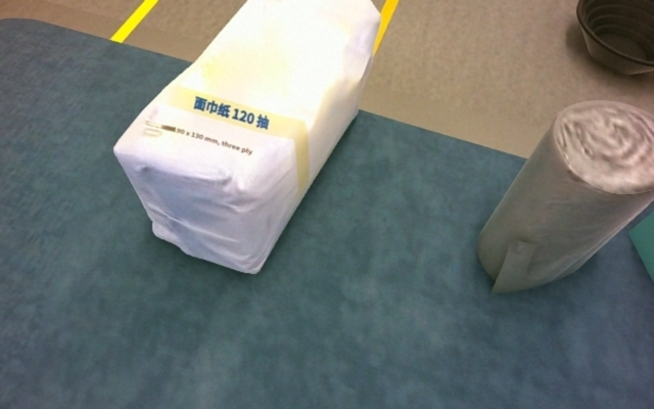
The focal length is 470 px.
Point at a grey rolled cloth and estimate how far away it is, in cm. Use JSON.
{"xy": [592, 147], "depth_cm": 24.8}
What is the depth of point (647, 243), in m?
0.354
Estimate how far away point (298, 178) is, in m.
0.317
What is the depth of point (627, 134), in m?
0.255
